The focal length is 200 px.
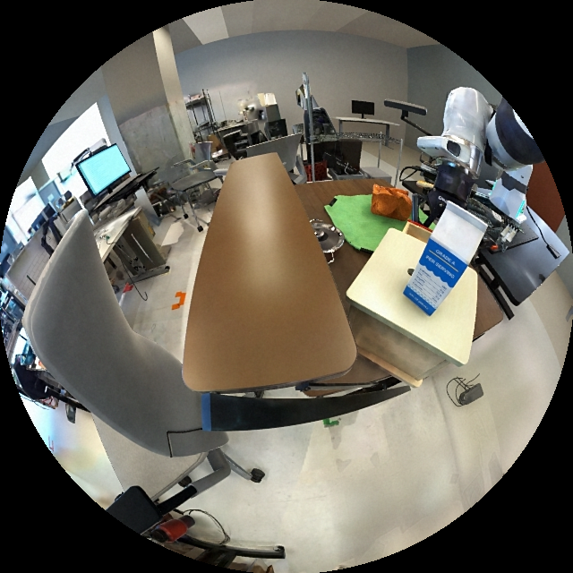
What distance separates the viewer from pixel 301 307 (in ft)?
0.558

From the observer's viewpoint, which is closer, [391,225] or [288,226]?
[288,226]

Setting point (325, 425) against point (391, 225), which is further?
point (325, 425)

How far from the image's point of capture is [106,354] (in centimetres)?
15.9

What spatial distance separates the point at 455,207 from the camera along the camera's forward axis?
0.104 m

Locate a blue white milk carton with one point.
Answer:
(437, 265)

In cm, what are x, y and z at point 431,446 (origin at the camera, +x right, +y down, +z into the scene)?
(70.3, 77.2, 54.7)

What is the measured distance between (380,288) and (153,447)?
0.388 m

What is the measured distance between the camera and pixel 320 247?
0.703ft

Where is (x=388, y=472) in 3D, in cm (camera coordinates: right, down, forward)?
(45.9, 83.9, 52.8)

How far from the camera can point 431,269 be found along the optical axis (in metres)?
0.138

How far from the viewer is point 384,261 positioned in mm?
212

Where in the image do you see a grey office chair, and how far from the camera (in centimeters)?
(138, 391), 21.6 centimeters

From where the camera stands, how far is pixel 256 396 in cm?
80.9

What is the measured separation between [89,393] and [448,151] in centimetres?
53.7

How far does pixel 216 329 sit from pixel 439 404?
1132 mm

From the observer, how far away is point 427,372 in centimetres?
18.2

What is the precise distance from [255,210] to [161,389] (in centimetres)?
39.6

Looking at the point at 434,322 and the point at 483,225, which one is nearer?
the point at 483,225
